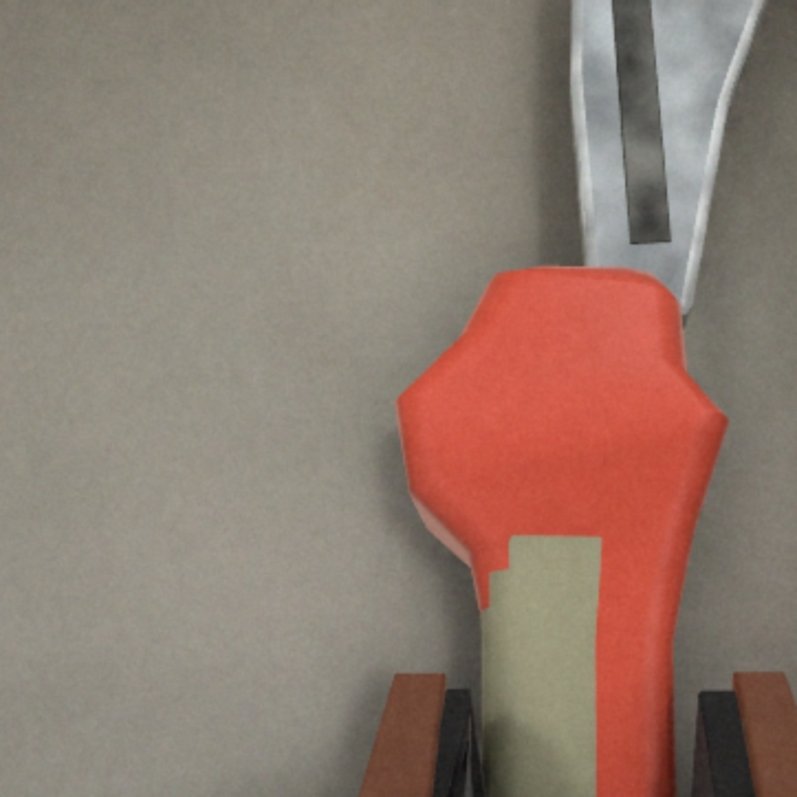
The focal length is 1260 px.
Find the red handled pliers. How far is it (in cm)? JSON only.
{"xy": [597, 412], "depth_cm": 11.3}
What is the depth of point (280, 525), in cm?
13.9
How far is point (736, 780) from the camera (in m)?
0.095
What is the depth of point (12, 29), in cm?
15.5
